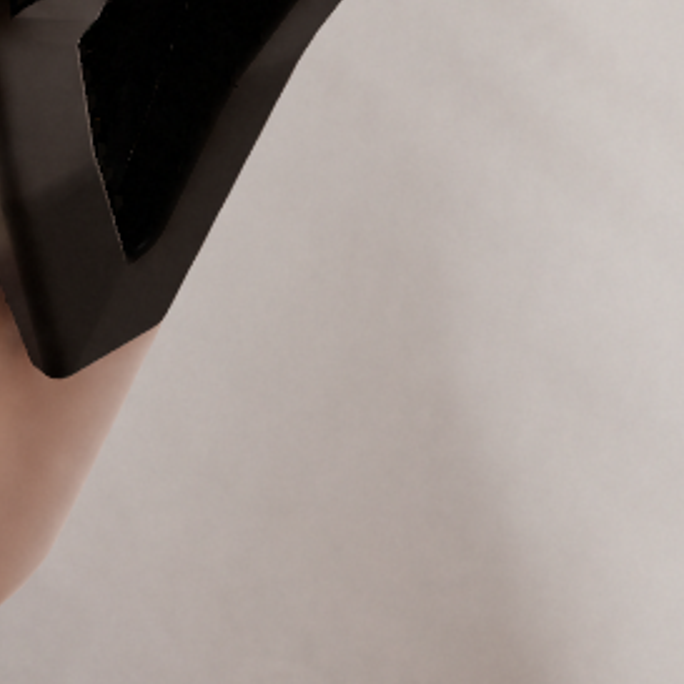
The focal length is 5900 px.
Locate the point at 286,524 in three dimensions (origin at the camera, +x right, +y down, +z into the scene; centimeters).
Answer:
(-0.8, 2.7, 86.9)

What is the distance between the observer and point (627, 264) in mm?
842

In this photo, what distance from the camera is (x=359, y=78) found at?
0.848 meters

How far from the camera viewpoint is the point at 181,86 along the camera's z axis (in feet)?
1.754

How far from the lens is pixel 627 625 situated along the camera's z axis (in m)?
0.856

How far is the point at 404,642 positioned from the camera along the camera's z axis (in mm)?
868

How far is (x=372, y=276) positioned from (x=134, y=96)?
31.4 cm

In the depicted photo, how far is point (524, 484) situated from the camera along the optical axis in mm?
855

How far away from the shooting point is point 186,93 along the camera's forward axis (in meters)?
0.534

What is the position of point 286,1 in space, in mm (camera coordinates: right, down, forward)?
(-5, -30, 525)

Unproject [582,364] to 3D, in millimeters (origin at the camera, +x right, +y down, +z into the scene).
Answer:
(35, 3, 848)

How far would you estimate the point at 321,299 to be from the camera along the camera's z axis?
0.859 meters

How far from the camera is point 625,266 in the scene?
84.2 centimetres
